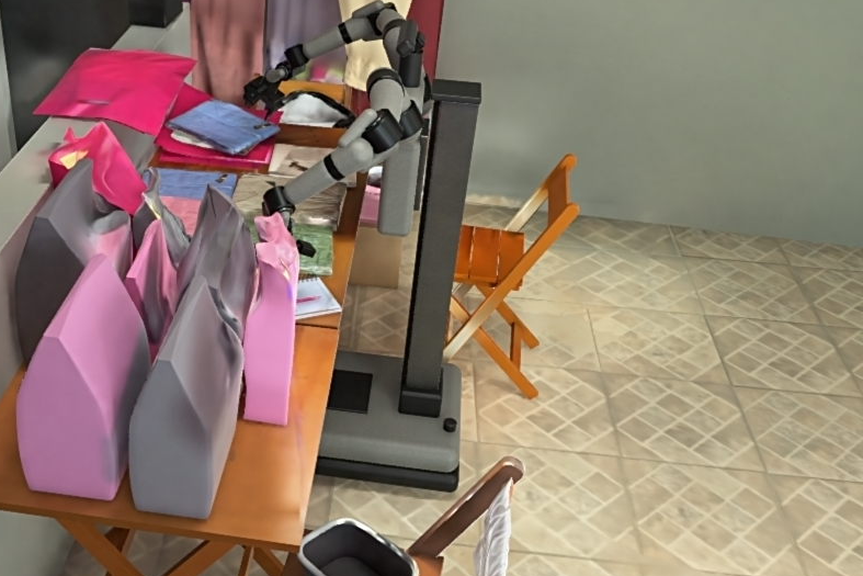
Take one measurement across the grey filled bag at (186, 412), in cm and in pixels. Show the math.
Physical size ≈ 40.1 cm
Endpoints: (156, 512), (217, 310)
Size in pixels = √((217 - 156)² + (512 - 310)²) = 211 px
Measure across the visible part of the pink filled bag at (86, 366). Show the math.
Physical size ≈ 45.6 cm
Endpoints: (57, 493), (111, 264)
Size in pixels = √((111 - 57)² + (493 - 264)²) = 235 px
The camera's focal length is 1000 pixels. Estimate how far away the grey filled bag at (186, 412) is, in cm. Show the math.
Distance = focal length · physical size / size in pixels = 1000 · 40.1 / 211 = 190.0 cm
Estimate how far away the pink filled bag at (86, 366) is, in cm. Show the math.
Distance = focal length · physical size / size in pixels = 1000 · 45.6 / 235 = 194.0 cm
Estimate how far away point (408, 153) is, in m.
2.603
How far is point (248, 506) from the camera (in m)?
1.949
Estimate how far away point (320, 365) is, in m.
2.332
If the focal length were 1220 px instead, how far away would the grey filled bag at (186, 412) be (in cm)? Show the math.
Distance = focal length · physical size / size in pixels = 1220 · 40.1 / 211 = 231.9 cm
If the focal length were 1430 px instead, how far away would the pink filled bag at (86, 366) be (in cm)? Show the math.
Distance = focal length · physical size / size in pixels = 1430 · 45.6 / 235 = 277.5 cm
